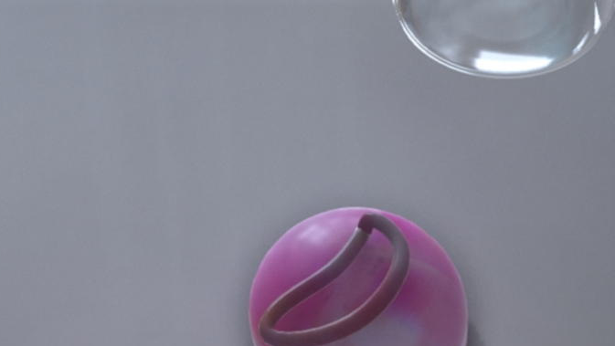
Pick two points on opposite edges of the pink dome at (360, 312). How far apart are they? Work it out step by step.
True span ≈ 4.7 cm
Edge pixels: (248, 312), (467, 312)
Span in pixels = 467 - 248 = 219 px
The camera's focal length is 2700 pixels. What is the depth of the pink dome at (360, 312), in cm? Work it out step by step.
Distance = focal length × true span / span in pixels = 2700 × 4.7 / 219 = 57.9 cm
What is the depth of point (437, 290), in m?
0.571
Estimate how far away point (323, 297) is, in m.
0.566
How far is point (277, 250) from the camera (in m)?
0.580
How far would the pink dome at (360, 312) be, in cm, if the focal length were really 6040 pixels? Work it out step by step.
Distance = focal length × true span / span in pixels = 6040 × 4.7 / 219 = 129.6 cm
